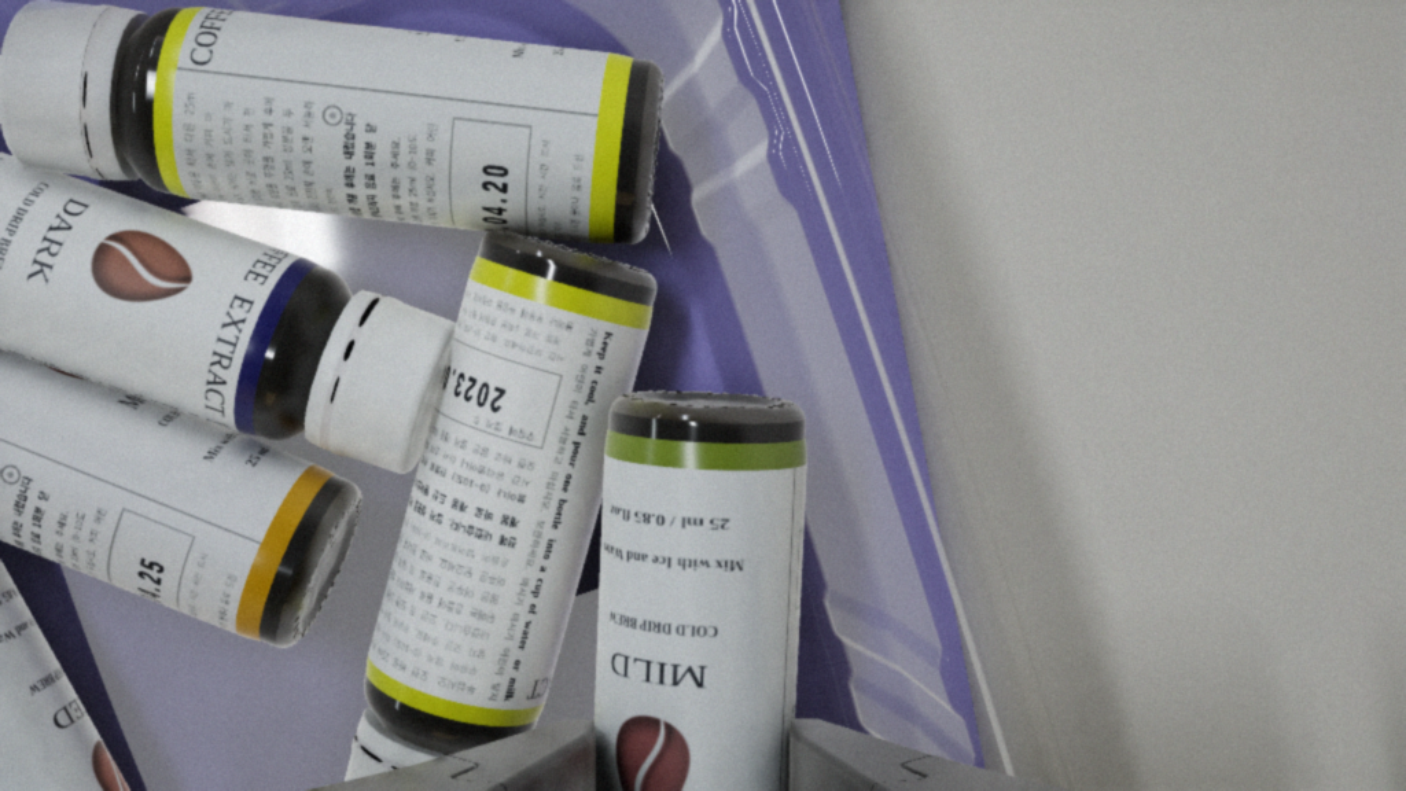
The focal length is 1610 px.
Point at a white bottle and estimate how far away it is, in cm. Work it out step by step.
Location: (677, 696)
Endpoints: (598, 589), (800, 596)
Apparent size = √((800 - 598)² + (596 - 589)²) = 202 px
Physical size ≈ 2.3 cm
Distance = focal length × physical size / apparent size = 1610 × 2.3 / 202 = 18.3 cm
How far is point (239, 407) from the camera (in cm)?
19.7
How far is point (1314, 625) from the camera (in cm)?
22.3
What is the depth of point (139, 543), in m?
0.20
